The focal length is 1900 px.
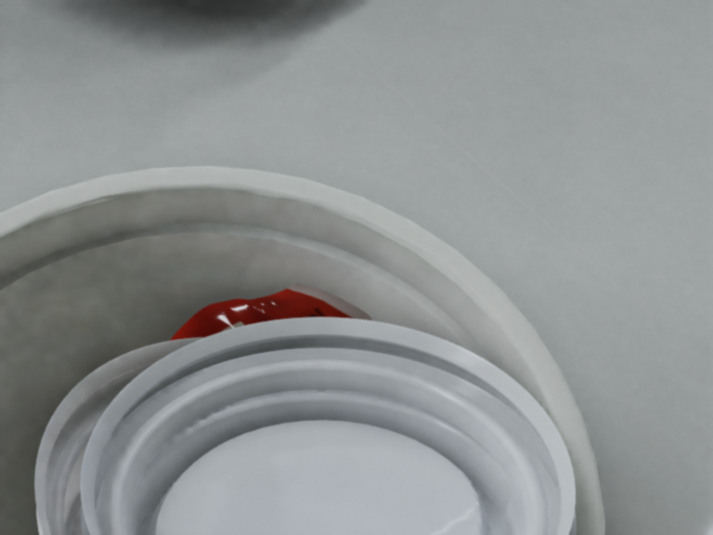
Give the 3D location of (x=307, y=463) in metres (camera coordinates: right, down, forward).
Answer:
(-0.010, 0.039, 0.380)

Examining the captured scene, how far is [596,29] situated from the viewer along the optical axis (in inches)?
19.54

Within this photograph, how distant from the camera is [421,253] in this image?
0.390 metres

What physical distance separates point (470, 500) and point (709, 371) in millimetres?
94

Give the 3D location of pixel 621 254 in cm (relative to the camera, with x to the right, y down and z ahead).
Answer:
(6.4, -0.3, 45.9)

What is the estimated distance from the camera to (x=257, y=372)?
1.271ft

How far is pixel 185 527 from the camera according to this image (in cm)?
36.4

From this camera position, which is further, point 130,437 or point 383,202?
point 383,202

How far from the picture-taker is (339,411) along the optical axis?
0.391 metres

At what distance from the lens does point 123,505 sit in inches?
14.09

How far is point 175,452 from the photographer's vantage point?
1.240 ft

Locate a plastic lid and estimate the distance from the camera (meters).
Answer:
(300, 483), 0.375 meters

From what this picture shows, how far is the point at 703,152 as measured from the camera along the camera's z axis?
1.565 feet

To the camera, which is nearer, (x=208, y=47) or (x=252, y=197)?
(x=252, y=197)

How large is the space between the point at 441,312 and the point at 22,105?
0.443 ft

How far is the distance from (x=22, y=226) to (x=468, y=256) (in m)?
0.117

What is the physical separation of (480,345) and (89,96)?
0.451 ft

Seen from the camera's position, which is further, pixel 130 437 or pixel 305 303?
pixel 305 303
